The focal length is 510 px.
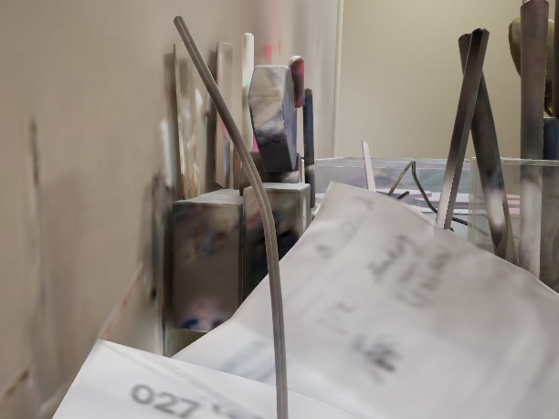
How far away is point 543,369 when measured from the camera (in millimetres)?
152

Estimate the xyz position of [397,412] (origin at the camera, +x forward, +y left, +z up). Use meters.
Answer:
(0.148, -0.035, -0.059)

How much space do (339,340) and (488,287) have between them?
5.3 centimetres

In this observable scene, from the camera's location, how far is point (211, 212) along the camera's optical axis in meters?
0.299

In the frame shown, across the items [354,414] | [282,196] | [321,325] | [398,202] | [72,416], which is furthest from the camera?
[282,196]

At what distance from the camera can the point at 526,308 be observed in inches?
6.41

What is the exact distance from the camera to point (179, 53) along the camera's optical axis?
0.294 meters

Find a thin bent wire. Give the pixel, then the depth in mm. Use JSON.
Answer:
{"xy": [393, 188], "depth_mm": 575}

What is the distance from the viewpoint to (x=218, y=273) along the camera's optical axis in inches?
11.89

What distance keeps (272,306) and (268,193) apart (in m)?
0.165

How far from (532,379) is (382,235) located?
0.065 m

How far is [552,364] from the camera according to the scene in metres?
0.152

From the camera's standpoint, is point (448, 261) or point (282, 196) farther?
point (282, 196)

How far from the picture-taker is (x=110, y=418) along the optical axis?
0.129 meters

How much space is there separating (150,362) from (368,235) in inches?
3.39

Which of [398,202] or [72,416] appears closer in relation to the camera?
[72,416]

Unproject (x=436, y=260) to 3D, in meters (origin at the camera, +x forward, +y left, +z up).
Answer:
(0.177, -0.055, -0.018)

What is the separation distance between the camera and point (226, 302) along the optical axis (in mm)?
303
